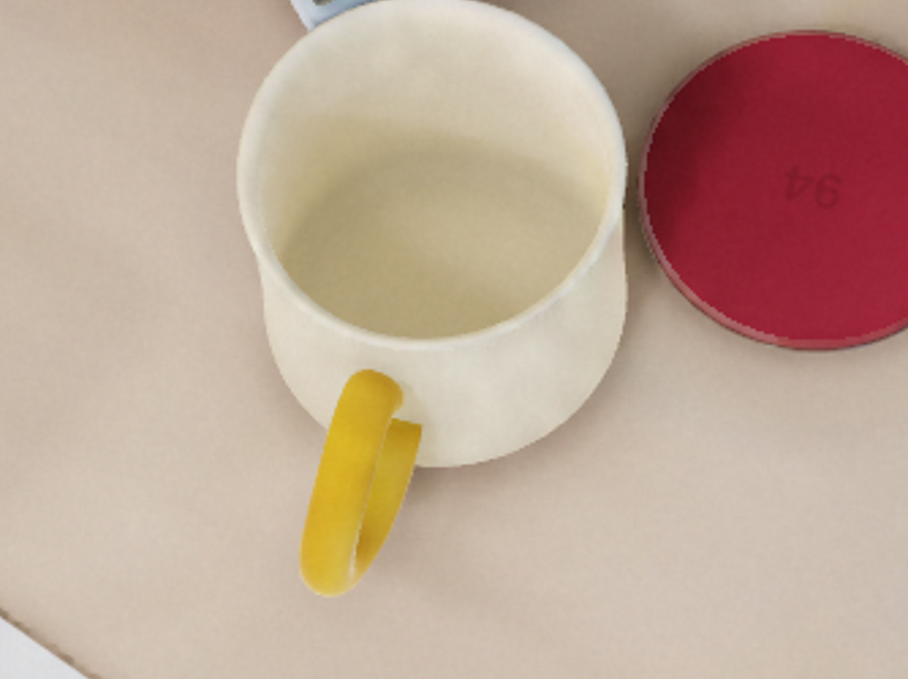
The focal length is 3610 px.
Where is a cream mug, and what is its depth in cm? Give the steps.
Location: (411, 175)
Edges: (263, 313), (621, 254)
Apparent span = sqrt((621 - 263)^2 + (313 - 254)^2) = 363 px
True span ≈ 9.2 cm
Distance = focal length * true span / apparent span = 3610 * 9.2 / 363 = 91.5 cm
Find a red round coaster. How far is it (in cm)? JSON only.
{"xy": [871, 207], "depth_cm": 97.1}
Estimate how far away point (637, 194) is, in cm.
97.5
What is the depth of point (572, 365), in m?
0.916
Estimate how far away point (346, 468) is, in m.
0.865
